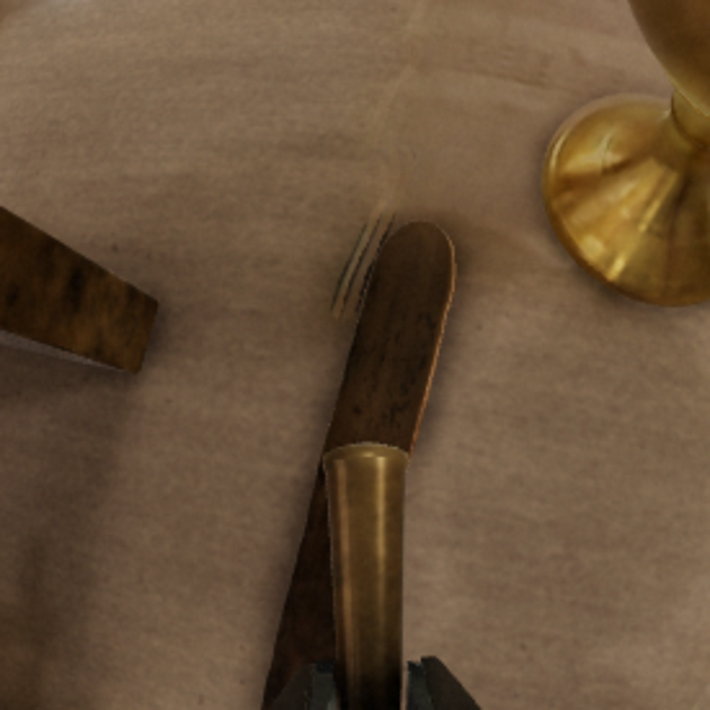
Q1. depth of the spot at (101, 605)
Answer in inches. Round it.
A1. approx. 12 in

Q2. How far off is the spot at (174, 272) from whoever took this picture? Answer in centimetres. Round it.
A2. approx. 32 cm

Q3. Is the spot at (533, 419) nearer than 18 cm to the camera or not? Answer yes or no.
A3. no

